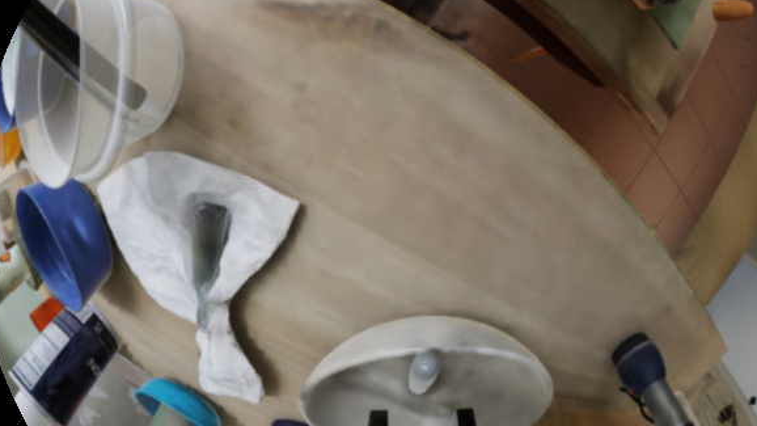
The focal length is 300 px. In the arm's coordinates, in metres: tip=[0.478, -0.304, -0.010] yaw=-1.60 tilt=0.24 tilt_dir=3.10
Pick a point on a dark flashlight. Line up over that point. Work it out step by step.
Dark flashlight: pixel (639, 370)
Where the gripper would land: (419, 388)
Offset right in the picture ≈ 0.178 m
Offset up in the picture ≈ -0.057 m (measured parallel to the ground, though from here the point appears above the landing spot)
Picture right, in the arm's axes = (cos(yaw), sin(yaw)) = (cos(-1.60), sin(-1.60)) = (-0.029, -1.000)
Picture up, in the arm's axes = (-sin(yaw), cos(yaw)) = (1.000, -0.029)
Move = offset right × picture right + offset up × picture up = 0.178 × (-0.029, -1.000) + (-0.057) × (1.000, -0.029) = (-0.062, -0.176) m
Target = tip + move = (0.478, -0.304) + (-0.062, -0.176) = (0.416, -0.480) m
Length of the move = √((-0.062)² + (-0.176)²) = 0.187 m
Already lined up (within 0.02 m)? 0.187 ≥ 0.02, so no
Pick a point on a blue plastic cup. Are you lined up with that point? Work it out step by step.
Blue plastic cup: pixel (73, 215)
Where the gripper would land: (419, 388)
Offset right in the picture ≈ -0.230 m
Offset up in the picture ≈ 0.072 m
Picture right, in the arm's axes = (cos(yaw), sin(yaw)) = (cos(-1.60), sin(-1.60)) = (-0.029, -1.000)
Picture up, in the arm's axes = (-sin(yaw), cos(yaw)) = (1.000, -0.029)
Move = offset right × picture right + offset up × picture up = -0.230 × (-0.029, -1.000) + 0.072 × (1.000, -0.029) = (0.079, 0.228) m
Target = tip + move = (0.478, -0.304) + (0.079, 0.228) = (0.557, -0.076) m
Length of the move = √(0.079² + 0.228²) = 0.241 m
Lined up (within 0.02 m)? 0.241 ≥ 0.02, so no
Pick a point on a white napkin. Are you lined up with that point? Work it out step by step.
White napkin: pixel (156, 224)
Where the gripper would land: (419, 388)
Offset right in the picture ≈ -0.163 m
Offset up in the picture ≈ 0.054 m
Picture right, in the arm's axes = (cos(yaw), sin(yaw)) = (cos(-1.60), sin(-1.60)) = (-0.029, -1.000)
Picture up, in the arm's axes = (-sin(yaw), cos(yaw)) = (1.000, -0.029)
Move = offset right × picture right + offset up × picture up = -0.163 × (-0.029, -1.000) + 0.054 × (1.000, -0.029) = (0.059, 0.161) m
Target = tip + move = (0.478, -0.304) + (0.059, 0.161) = (0.537, -0.143) m
Length of the move = √(0.059² + 0.161²) = 0.171 m
Lined up (within 0.02 m)? 0.171 ≥ 0.02, so no
